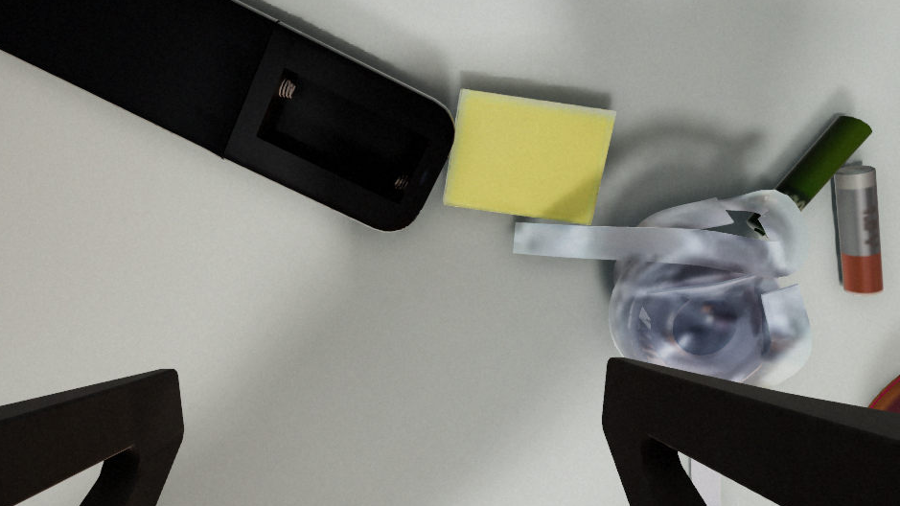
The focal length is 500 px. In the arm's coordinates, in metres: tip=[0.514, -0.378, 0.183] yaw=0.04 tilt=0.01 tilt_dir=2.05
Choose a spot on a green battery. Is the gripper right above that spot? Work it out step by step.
Green battery: at (852, 132)
Where the gripper would land: (400, 259)
Gap right in the image ≈ 0.142 m
Gap up in the image ≈ 0.045 m
Image right, in the arm's axes = (cos(yaw), sin(yaw)) = (cos(0.04), sin(0.04)) = (0.999, 0.040)
Image up, in the arm's axes = (-sin(yaw), cos(yaw)) = (-0.040, 0.999)
Move = gap right · image right + gap up · image up = 0.142 · (0.999, 0.040) + 0.045 · (-0.040, 0.999) = (0.140, 0.051) m
New position = tip + move = (0.514, -0.378) + (0.140, 0.051) = (0.654, -0.327) m
Distance to move = √(0.140² + 0.051²) = 0.149 m
Lined up (within 0.02 m)? 0.149 ≥ 0.02, so no
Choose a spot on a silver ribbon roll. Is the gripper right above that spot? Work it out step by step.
Silver ribbon roll: at (726, 289)
Where the gripper would land: (400, 259)
Gap right in the image ≈ 0.098 m
Gap up in the image ≈ -0.001 m
Image right, in the arm's axes = (cos(yaw), sin(yaw)) = (cos(0.04), sin(0.04)) = (0.999, 0.040)
Image up, in the arm's axes = (-sin(yaw), cos(yaw)) = (-0.040, 0.999)
Move = gap right · image right + gap up · image up = 0.098 · (0.999, 0.040) + (-0.001) · (-0.040, 0.999) = (0.098, 0.003) m
New position = tip + move = (0.514, -0.378) + (0.098, 0.003) = (0.612, -0.375) m
Distance to move = √(0.098² + 0.003²) = 0.098 m
Lined up (within 0.02 m)? 0.098 ≥ 0.02, so no
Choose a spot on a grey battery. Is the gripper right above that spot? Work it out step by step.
Grey battery: at (865, 241)
Where the gripper would land: (400, 259)
Gap right in the image ≈ 0.153 m
Gap up in the image ≈ 0.010 m
Image right, in the arm's axes = (cos(yaw), sin(yaw)) = (cos(0.04), sin(0.04)) = (0.999, 0.040)
Image up, in the arm's axes = (-sin(yaw), cos(yaw)) = (-0.040, 0.999)
Move = gap right · image right + gap up · image up = 0.153 · (0.999, 0.040) + 0.010 · (-0.040, 0.999) = (0.152, 0.016) m
New position = tip + move = (0.514, -0.378) + (0.152, 0.016) = (0.666, -0.362) m
Distance to move = √(0.152² + 0.016²) = 0.153 m
Lined up (within 0.02 m)? 0.153 ≥ 0.02, so no
